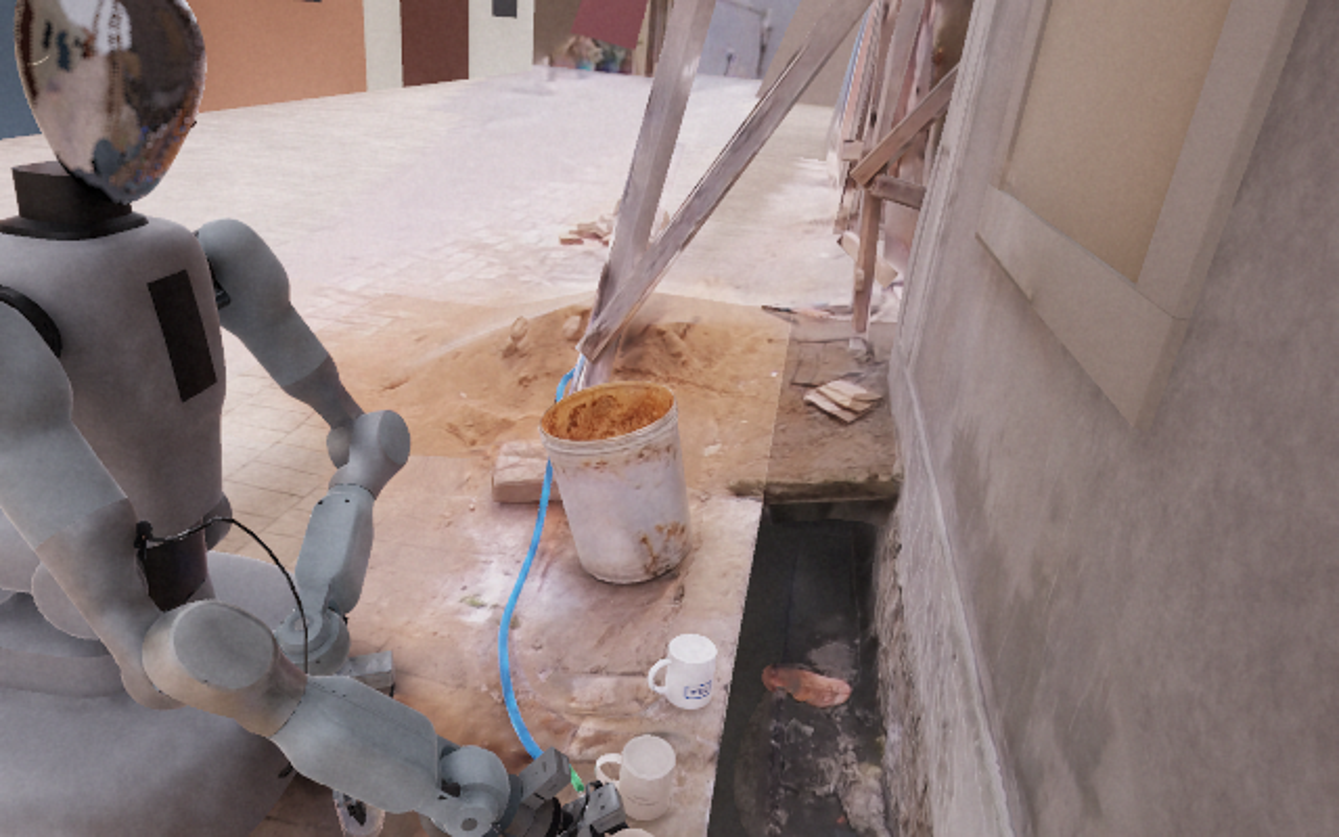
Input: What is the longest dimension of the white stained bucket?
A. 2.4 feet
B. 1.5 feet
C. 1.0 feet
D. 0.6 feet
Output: B.
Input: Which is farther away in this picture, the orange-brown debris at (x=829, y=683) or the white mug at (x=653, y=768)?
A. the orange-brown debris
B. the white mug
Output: A.
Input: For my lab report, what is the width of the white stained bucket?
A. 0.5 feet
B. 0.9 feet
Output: B.
